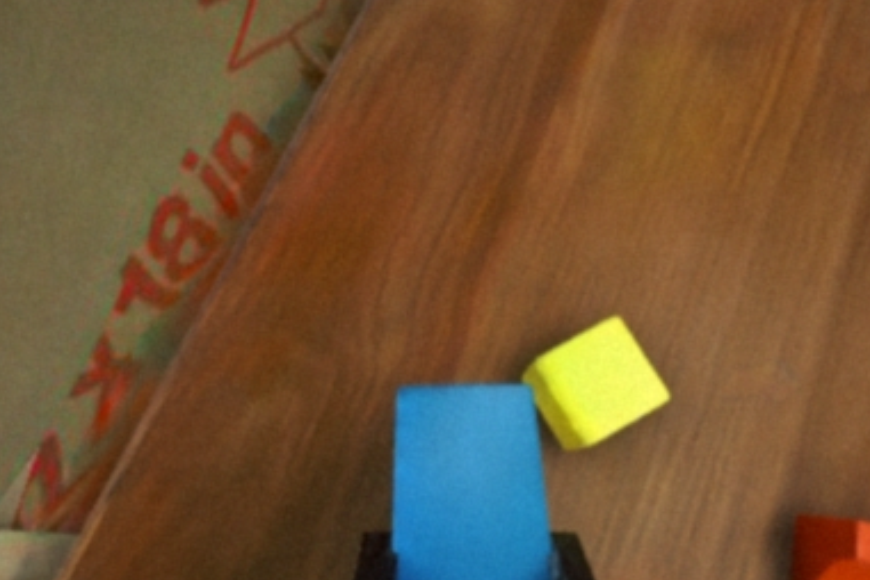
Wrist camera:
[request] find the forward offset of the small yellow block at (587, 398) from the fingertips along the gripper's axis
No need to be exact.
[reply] Close to 6 centimeters.
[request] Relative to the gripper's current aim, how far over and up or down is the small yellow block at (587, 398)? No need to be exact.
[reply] Approximately 4 centimeters to the right and 2 centimeters up.
